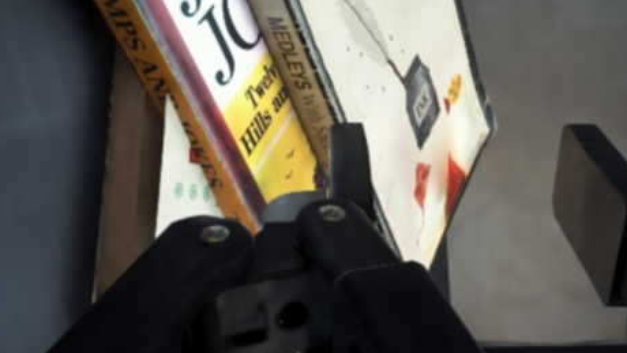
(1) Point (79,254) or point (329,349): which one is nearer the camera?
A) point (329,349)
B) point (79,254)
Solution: A)
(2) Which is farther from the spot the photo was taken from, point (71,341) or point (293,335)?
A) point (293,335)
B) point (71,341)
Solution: A)
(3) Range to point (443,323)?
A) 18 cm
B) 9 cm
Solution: B)
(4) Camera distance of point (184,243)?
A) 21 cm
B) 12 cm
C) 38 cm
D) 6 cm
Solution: B)
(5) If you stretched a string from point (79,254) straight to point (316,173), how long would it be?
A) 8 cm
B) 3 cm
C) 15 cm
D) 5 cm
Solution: A)
